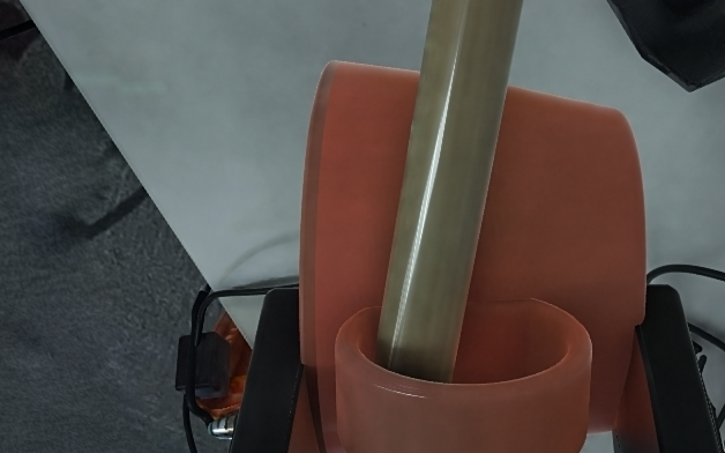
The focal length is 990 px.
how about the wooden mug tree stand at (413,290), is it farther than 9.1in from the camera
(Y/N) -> N.
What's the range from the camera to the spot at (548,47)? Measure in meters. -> About 0.439m.
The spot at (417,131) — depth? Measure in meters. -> About 0.098m.
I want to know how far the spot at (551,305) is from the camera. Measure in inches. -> About 4.4in.
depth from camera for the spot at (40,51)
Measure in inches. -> About 55.6in.
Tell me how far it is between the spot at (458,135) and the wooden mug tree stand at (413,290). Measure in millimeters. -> About 17mm.
